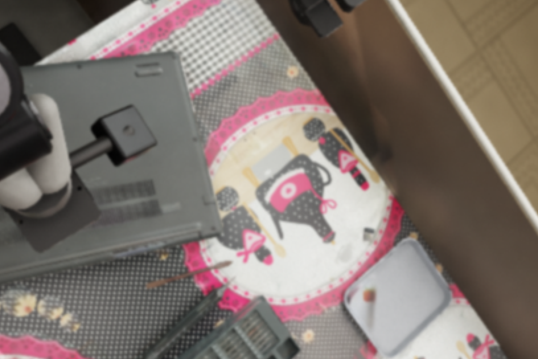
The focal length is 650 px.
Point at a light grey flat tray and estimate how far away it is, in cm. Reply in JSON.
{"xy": [391, 309], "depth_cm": 93.0}
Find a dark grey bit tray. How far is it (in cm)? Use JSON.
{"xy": [245, 347], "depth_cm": 80.5}
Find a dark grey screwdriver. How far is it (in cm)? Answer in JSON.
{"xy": [213, 300], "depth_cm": 81.5}
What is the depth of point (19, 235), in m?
0.725
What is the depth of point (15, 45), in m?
1.245
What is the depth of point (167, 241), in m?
0.787
